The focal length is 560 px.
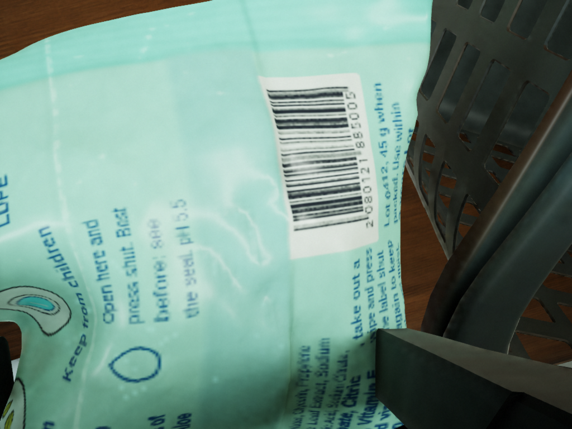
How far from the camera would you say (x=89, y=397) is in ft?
0.221

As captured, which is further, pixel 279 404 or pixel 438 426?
pixel 279 404

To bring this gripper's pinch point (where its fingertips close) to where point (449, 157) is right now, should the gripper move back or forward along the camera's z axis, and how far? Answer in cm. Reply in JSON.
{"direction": "forward", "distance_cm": 8.5}

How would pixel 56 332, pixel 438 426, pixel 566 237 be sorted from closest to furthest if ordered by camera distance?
pixel 438 426 → pixel 56 332 → pixel 566 237

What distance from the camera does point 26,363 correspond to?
3.03 inches

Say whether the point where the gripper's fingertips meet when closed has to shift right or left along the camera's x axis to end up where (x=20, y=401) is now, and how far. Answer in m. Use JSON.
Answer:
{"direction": "left", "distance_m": 0.017}

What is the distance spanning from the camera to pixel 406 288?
0.494 metres

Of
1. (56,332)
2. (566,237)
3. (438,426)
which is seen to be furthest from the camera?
(566,237)

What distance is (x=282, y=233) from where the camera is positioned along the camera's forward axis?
72 millimetres

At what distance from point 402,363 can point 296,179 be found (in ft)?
0.088

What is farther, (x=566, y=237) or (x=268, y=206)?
(x=566, y=237)

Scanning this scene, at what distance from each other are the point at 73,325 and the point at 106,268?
1.3cm

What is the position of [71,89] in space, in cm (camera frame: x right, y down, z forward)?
(-2.8, -1.6, 7.3)

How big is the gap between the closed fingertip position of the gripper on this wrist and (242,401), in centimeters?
2.8

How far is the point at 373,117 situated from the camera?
0.083m

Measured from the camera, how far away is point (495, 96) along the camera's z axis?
0.378m

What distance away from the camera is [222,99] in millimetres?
74

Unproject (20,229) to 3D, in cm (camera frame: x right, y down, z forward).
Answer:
(-3.1, 0.2, 6.5)

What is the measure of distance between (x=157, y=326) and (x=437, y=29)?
188 mm

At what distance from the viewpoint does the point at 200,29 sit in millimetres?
80

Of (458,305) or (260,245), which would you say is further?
(458,305)

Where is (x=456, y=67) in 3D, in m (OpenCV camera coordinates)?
(0.059, -0.051, 0.195)

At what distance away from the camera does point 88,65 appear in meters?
0.075

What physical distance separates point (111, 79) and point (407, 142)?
4.4 cm

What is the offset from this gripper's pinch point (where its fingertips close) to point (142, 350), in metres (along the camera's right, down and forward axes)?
(0.001, -0.012, -0.033)
